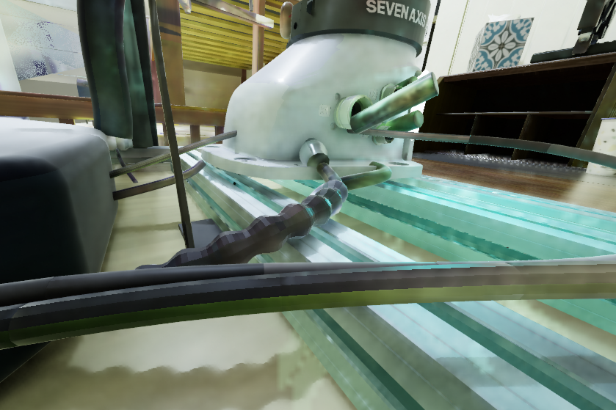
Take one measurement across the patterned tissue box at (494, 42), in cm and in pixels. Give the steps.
True size: about 15.8 cm
Opposite edges: (475, 36), (522, 52)
Apparent size = sqrt((522 - 475)^2 + (52 - 36)^2) = 50 px
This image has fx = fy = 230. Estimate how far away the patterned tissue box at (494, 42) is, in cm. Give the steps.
Depth = focal length * true size / apparent size = 230 * 15.8 / 50 = 72.7 cm
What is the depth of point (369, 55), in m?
0.177
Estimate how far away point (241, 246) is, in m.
0.076
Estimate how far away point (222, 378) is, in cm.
7.8
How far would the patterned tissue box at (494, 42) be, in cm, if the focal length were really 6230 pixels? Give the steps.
Depth = focal length * true size / apparent size = 6230 * 15.8 / 50 = 1968.7 cm
